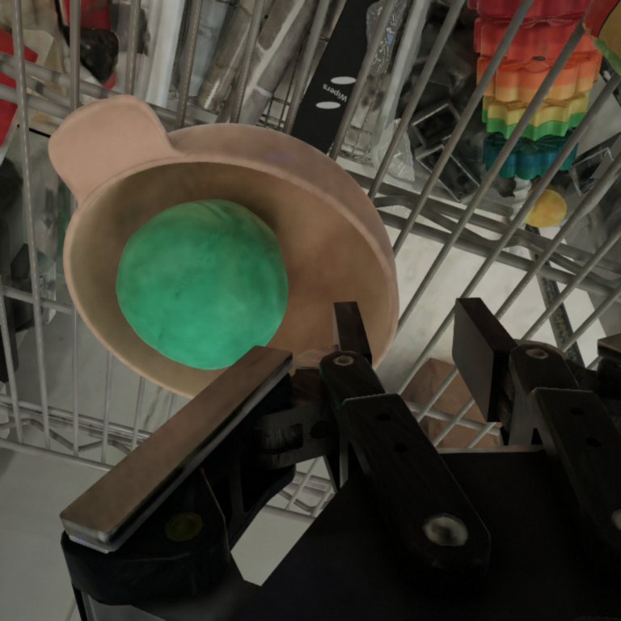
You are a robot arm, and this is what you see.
From the camera's point of view, is the surface at (x=170, y=183) more than 40 centimeters away? Write 1 for yes and 0 for no.
=> 0
Quick one: the surface at (x=488, y=386) or the surface at (x=438, y=61), which is farther out from the camera?
=> the surface at (x=438, y=61)
Between the surface at (x=539, y=446) and the surface at (x=460, y=303), what's the distance? In centimeters, please. Round it.
=> 7 centimeters
